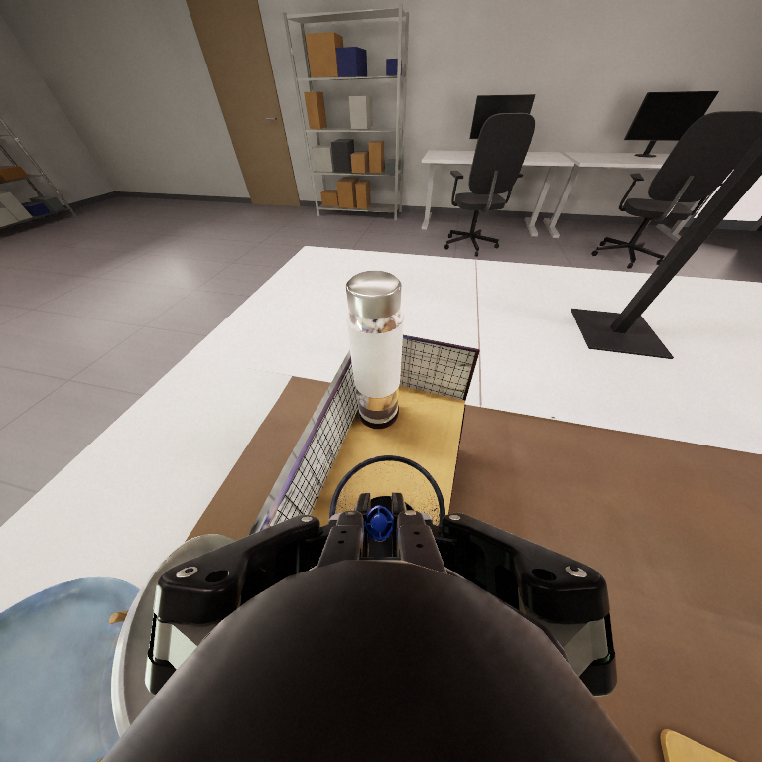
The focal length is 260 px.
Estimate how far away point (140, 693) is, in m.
0.203
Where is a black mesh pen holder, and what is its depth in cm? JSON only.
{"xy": [411, 462], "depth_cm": 22.6}
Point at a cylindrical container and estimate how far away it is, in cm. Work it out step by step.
Position in the image: (381, 352)
Endpoints: (350, 349), (401, 349)
Size in the image = 401 - 350 = 51 px
Physical size ≈ 5.5 cm
Depth = focal length × physical size / size in the image = 260 × 5.5 / 51 = 28.0 cm
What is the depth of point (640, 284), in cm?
94.2
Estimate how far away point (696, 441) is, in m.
0.519
